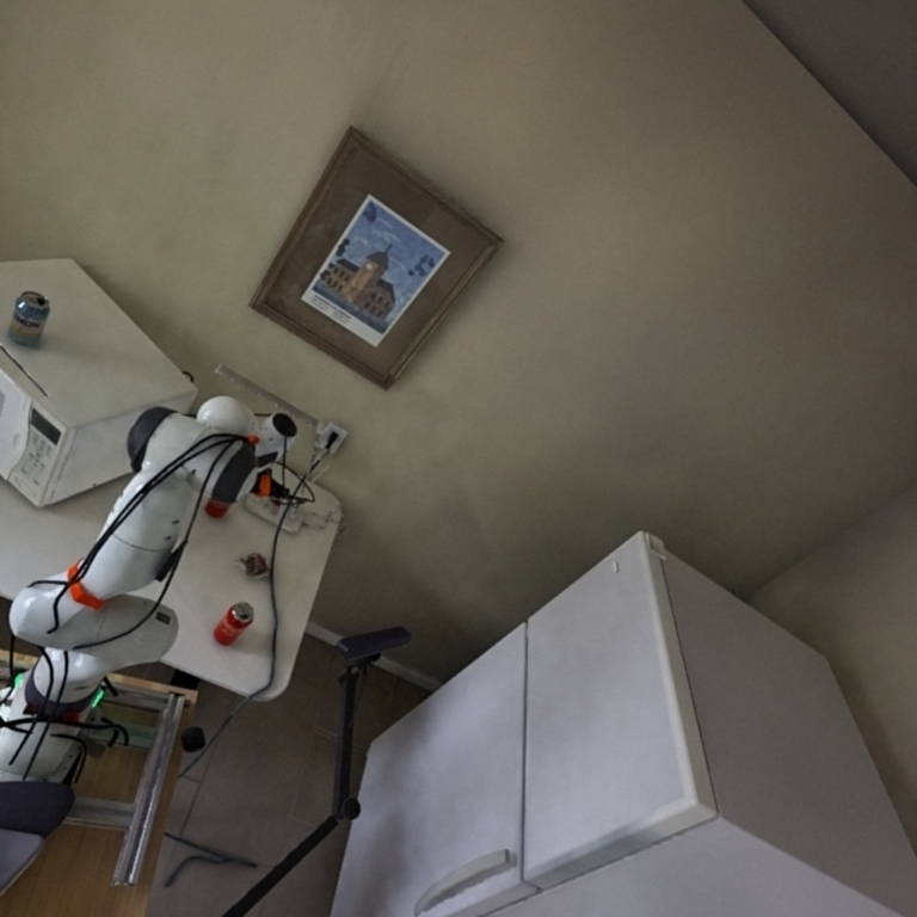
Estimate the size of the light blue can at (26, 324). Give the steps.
Real size ≈ 12.8 cm
Edges: (21, 346), (36, 292)
Apparent size = √((36 − 21)² + (346 − 292)²) = 56 px
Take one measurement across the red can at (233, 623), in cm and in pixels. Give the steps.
Real size ≈ 12.4 cm
Edges: (219, 643), (249, 604)
Apparent size = √((249 − 219)² + (643 − 604)²) = 49 px
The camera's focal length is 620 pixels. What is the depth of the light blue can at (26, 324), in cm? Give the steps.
Distance = focal length × real size ÷ apparent size = 620 × 12.8 ÷ 56 = 141.7 cm
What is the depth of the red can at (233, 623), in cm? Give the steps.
Distance = focal length × real size ÷ apparent size = 620 × 12.4 ÷ 49 = 156.9 cm
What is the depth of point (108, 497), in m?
1.662
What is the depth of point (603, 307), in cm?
175.2
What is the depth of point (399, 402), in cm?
196.6
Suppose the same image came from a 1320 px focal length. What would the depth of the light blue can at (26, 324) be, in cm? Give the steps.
Distance = focal length × real size ÷ apparent size = 1320 × 12.8 ÷ 56 = 301.7 cm
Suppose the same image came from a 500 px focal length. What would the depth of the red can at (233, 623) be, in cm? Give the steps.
Distance = focal length × real size ÷ apparent size = 500 × 12.4 ÷ 49 = 126.5 cm
